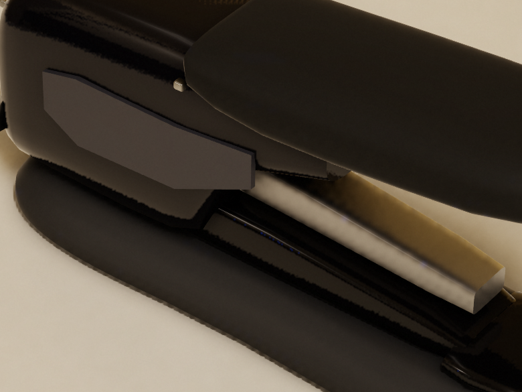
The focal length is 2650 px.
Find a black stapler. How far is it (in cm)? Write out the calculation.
Location: (195, 114)
Edge pixels: (257, 349), (372, 13)
Apparent size = √((372 − 257)² + (349 − 13)²) = 355 px
Real size ≈ 6.2 cm
Depth = focal length × real size ÷ apparent size = 2650 × 6.2 ÷ 355 = 46.3 cm
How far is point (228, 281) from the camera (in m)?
0.462
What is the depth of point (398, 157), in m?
0.416
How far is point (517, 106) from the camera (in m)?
0.417
